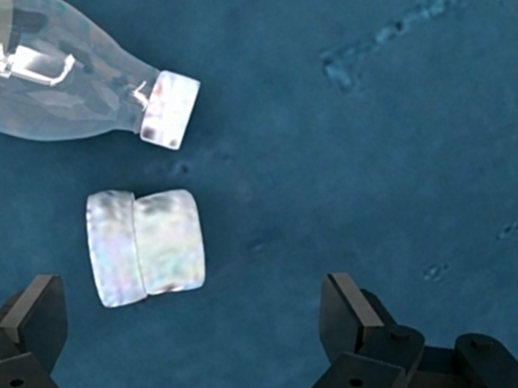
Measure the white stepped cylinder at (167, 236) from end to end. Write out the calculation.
Physical span ≈ 4.6 cm
Edges: (161, 192), (176, 290)
Span in pixels = √((176 - 161)² + (290 - 192)²) = 99 px
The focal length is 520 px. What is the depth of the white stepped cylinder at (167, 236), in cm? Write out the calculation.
Depth = focal length · physical span / span in pixels = 520 · 4.6 / 99 = 24.2 cm
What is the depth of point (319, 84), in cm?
24.5
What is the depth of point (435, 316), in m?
0.290
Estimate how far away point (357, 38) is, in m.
0.237
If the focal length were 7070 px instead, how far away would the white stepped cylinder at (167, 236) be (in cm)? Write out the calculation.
Depth = focal length · physical span / span in pixels = 7070 · 4.6 / 99 = 328.5 cm
